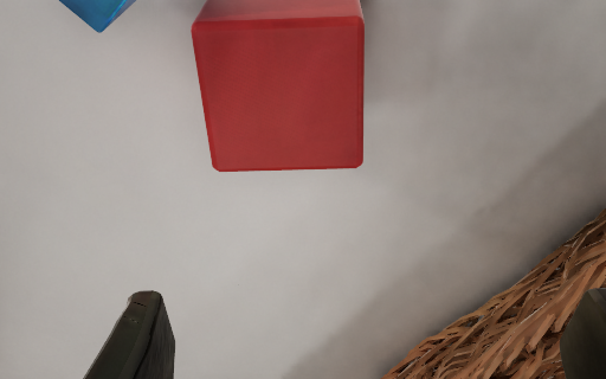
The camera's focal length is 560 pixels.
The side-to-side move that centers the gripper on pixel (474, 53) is 5 cm to the right.
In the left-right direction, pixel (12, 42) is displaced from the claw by 12 cm to the left.
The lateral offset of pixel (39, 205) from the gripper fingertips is 13 cm to the left.
